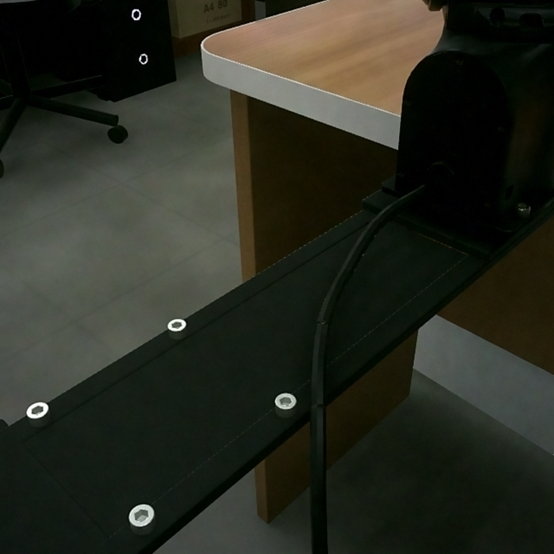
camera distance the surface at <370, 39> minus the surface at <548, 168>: 268 millimetres
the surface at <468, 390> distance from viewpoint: 1176 millimetres
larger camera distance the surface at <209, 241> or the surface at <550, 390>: the surface at <209, 241>
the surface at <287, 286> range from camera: 330 millimetres
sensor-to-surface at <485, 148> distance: 312 millimetres
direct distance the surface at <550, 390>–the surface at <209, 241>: 929 millimetres
